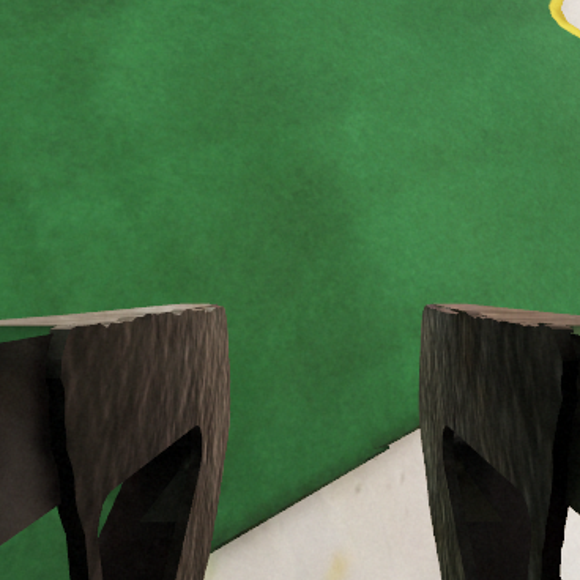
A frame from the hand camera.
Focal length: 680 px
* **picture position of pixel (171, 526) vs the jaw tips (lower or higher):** lower
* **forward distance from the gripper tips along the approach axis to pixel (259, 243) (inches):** 4.7
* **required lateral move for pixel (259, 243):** left
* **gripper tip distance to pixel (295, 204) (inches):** 5.4
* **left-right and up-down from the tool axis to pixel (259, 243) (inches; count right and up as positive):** -0.9, -0.9
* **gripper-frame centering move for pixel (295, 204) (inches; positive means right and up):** -0.5, -0.6
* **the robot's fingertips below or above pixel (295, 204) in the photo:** below
